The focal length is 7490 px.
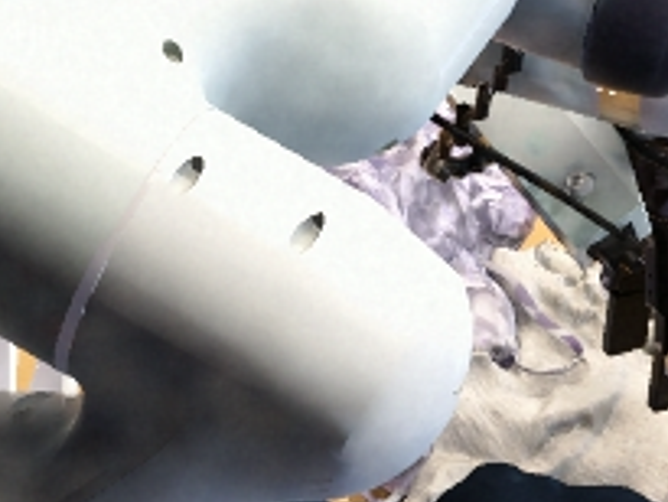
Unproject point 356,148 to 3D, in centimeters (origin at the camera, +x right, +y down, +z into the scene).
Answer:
(0.8, -3.8, 276.6)

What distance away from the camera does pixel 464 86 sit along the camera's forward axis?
11.004ft

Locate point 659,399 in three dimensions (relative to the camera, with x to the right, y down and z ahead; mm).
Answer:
(155, 70, 3558)

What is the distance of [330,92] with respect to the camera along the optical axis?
107.86 inches

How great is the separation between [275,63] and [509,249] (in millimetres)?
975

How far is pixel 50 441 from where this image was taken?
2.710 m

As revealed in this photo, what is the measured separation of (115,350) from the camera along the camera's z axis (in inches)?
104.38

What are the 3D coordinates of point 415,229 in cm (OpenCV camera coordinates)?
(3.9, -1.0, 362.5)

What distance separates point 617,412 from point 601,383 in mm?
16

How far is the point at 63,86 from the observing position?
265.9 cm

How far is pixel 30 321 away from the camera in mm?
2663

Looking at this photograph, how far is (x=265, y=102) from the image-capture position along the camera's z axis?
274.4cm

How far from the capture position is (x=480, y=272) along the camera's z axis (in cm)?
366.1

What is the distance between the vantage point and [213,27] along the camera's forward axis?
2.704 meters
